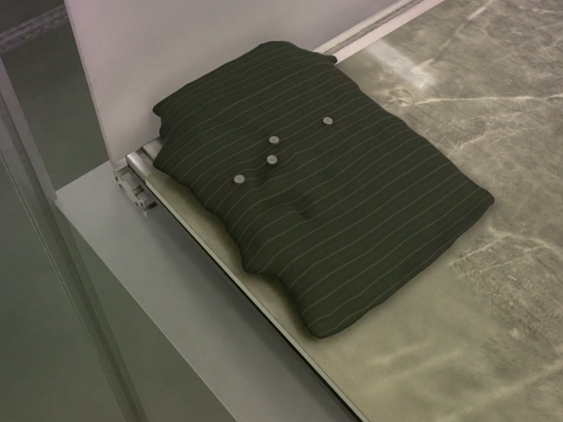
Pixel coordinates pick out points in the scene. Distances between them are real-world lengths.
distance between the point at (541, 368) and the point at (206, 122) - 35 centimetres.
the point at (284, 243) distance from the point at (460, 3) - 40 centimetres.
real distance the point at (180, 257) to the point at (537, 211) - 34 centimetres.
